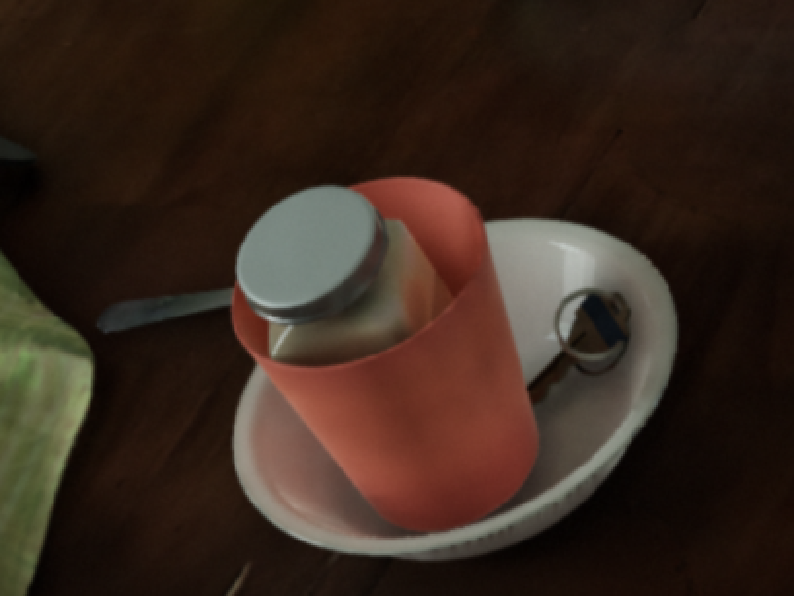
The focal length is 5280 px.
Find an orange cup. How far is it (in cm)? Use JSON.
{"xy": [411, 421], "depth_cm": 151.1}
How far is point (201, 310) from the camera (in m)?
1.669
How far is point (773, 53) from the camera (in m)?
1.670
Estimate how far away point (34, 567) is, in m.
1.609
